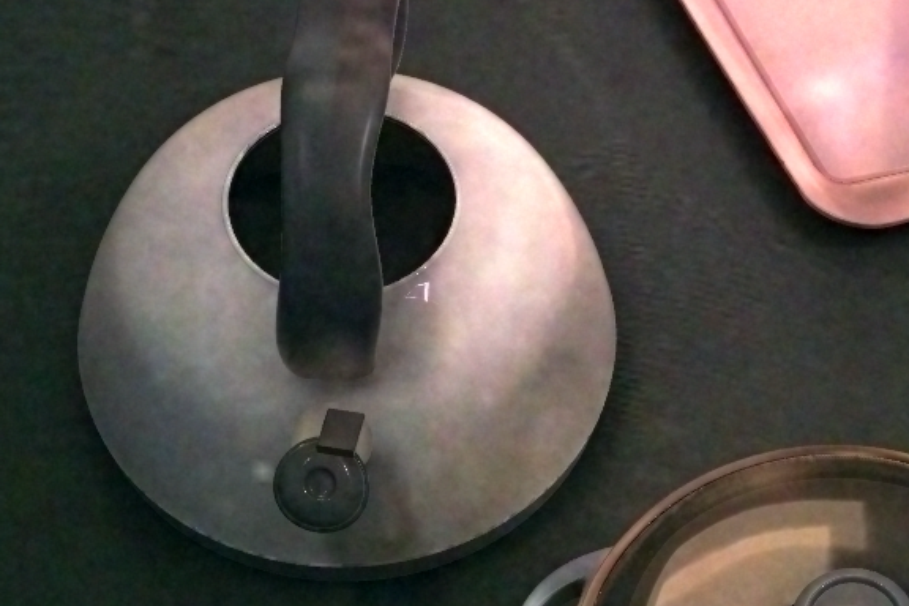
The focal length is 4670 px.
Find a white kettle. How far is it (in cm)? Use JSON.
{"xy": [381, 368], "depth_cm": 104.9}
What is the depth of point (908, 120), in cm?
116.4
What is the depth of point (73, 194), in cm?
114.8
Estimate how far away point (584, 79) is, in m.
1.171
